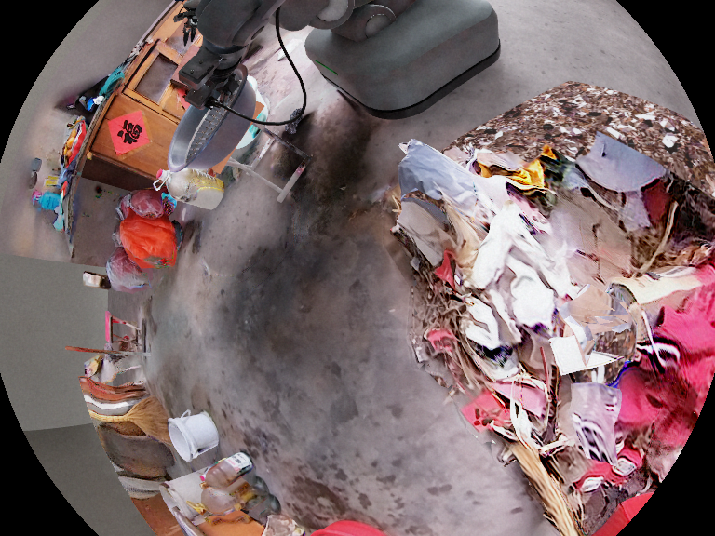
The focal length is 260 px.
pixel (269, 124) depth:
352 millimetres
pixel (486, 295) depth estimate:
526 millimetres
camera depth of pixel (548, 116):
514 millimetres
Distance (pixel (587, 223), pixel (548, 116)):
343 millimetres
lens-to-pixel (576, 448) distance:
343 millimetres
depth of pixel (519, 201):
509 millimetres
pixel (587, 223) distance to camera:
449 millimetres
